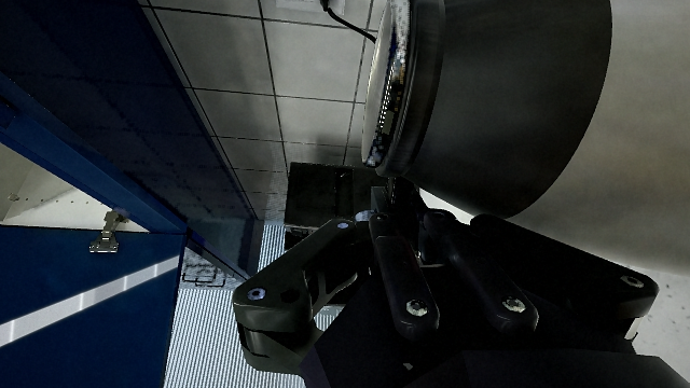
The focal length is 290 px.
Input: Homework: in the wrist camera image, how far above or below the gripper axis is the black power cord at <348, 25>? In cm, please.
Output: 14.2cm up.
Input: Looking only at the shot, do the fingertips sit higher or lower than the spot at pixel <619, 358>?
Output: Higher.
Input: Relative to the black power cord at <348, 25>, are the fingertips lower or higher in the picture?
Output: Lower.
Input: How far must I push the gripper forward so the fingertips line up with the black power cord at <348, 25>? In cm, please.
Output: About 40.6cm.
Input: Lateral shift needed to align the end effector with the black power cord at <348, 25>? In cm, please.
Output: 1.0cm to the left.
